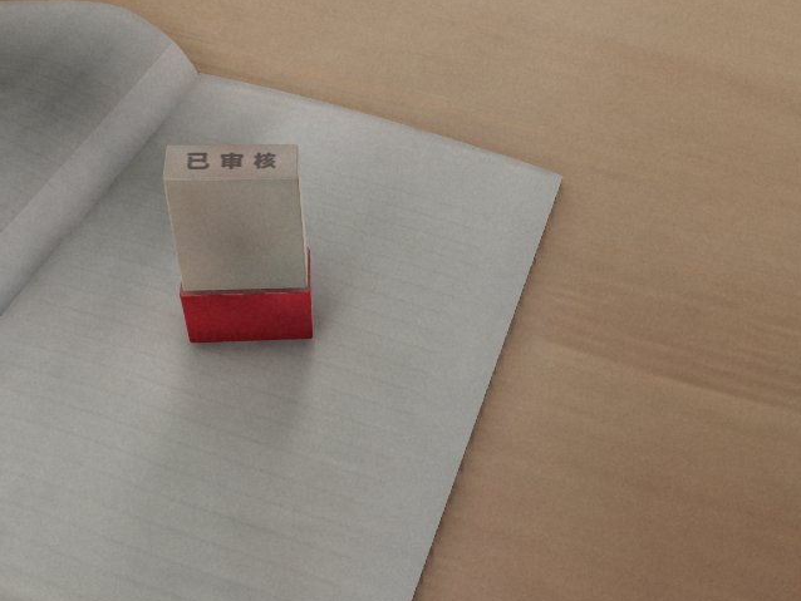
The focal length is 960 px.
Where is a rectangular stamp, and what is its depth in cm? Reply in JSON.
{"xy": [241, 271], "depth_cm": 27.2}
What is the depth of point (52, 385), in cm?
27.6
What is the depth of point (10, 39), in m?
0.35
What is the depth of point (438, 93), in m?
0.39
